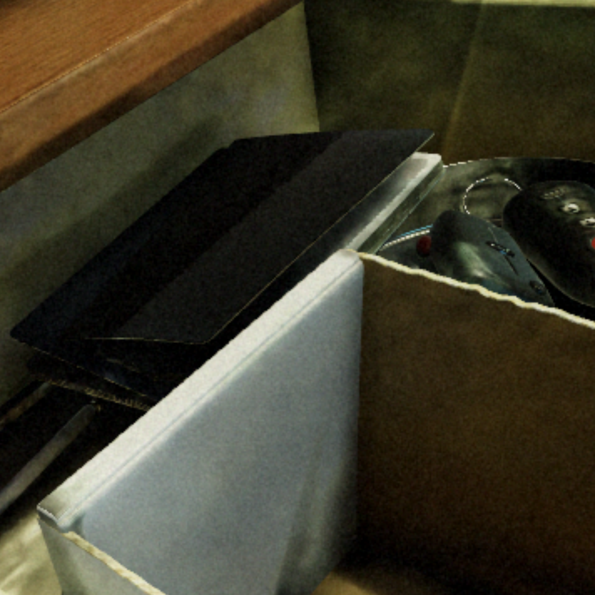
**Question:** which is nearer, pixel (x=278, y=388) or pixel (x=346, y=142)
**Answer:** pixel (x=278, y=388)

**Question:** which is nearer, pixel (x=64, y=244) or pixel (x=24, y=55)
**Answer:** pixel (x=24, y=55)

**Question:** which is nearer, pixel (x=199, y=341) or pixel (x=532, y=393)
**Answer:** pixel (x=532, y=393)

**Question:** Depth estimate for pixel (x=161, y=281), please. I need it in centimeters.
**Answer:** 30.0

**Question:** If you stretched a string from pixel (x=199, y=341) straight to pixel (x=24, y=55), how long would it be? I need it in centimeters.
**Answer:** 8.4

